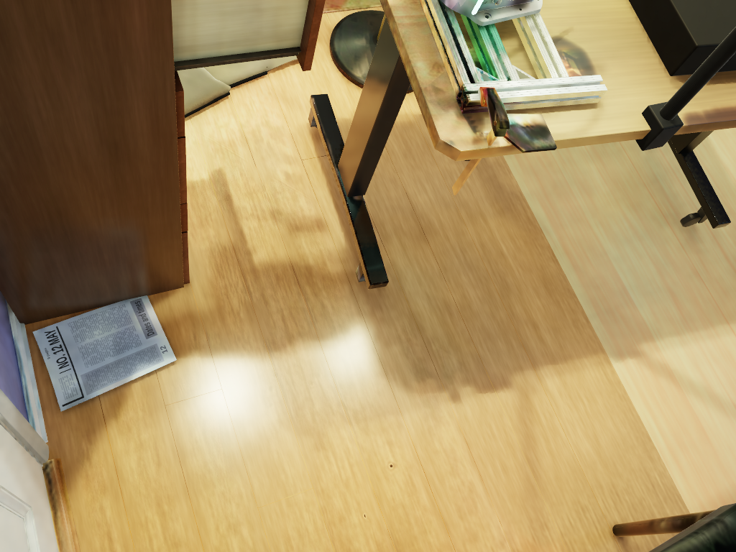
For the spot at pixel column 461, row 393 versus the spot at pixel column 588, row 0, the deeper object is the spot at pixel column 461, row 393.
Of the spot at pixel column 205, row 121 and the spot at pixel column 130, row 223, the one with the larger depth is the spot at pixel column 205, row 121.
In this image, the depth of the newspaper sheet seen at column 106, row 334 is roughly 5.5 feet.
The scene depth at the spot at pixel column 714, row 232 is 7.5 feet.
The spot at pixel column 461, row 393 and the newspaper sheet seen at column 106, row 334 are 3.0 feet apart.
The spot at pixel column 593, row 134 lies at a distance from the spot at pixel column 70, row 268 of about 3.7 feet.
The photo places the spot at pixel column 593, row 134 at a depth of 4.3 feet.
